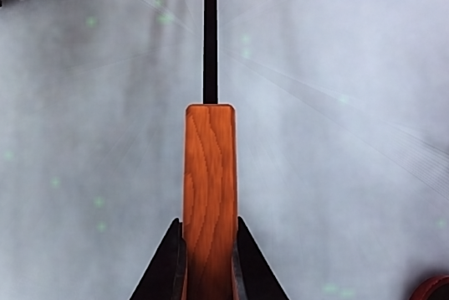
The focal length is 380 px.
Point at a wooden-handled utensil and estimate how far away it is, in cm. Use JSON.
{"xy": [216, 208], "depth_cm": 9.2}
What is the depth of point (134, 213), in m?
0.16
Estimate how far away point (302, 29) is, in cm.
18.8
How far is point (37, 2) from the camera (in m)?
0.19
